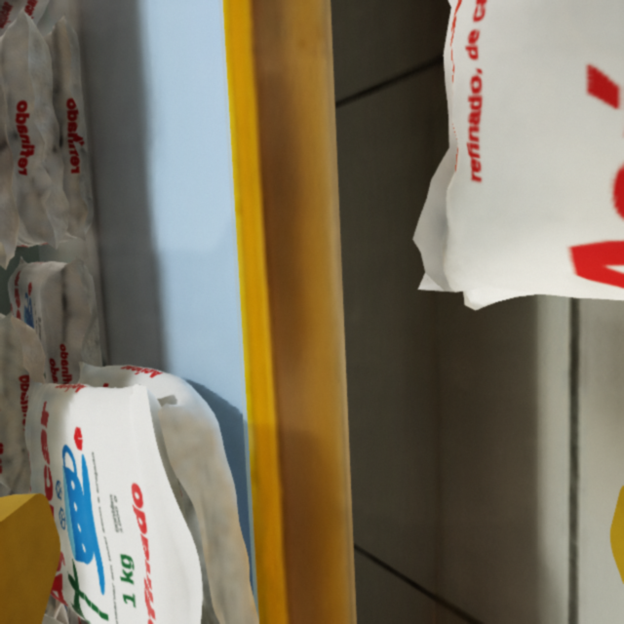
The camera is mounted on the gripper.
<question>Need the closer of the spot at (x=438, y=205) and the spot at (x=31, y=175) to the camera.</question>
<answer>spot at (x=438, y=205)</answer>
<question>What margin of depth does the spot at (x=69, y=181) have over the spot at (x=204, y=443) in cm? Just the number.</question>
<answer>20.0</answer>
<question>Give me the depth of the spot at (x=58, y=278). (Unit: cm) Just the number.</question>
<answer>43.0</answer>
